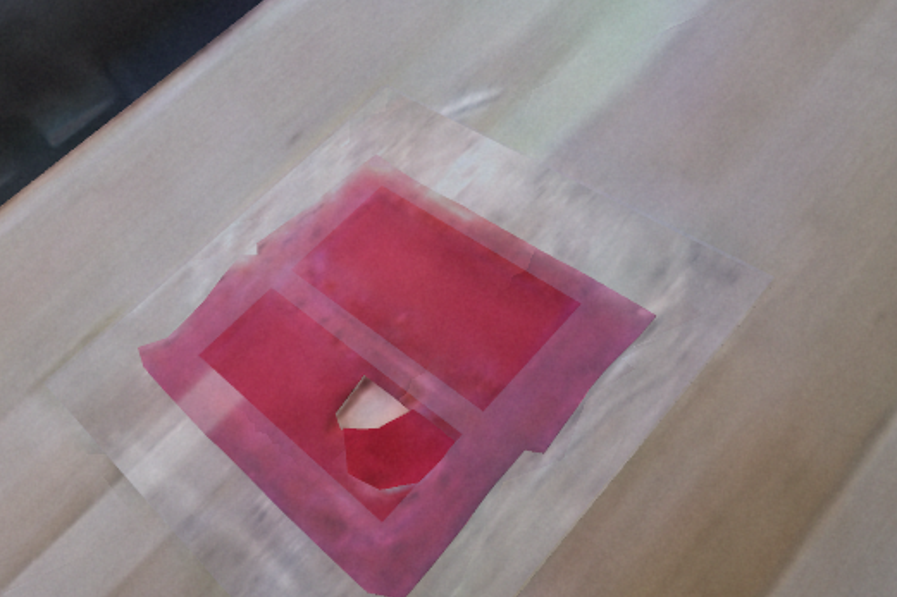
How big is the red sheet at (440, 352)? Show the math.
True size ≈ 19.7 cm
Edge pixels: (201, 562), (617, 198)
Size in pixels = √((617 - 201)² + (562 - 198)²) = 553 px
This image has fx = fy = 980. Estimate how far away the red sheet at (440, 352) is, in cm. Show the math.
Distance = focal length · true size / size in pixels = 980 · 19.7 / 553 = 34.9 cm
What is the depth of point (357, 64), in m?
0.484
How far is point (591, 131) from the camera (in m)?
0.413
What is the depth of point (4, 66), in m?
0.973
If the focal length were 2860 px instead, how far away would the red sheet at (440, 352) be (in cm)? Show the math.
Distance = focal length · true size / size in pixels = 2860 · 19.7 / 553 = 101.9 cm
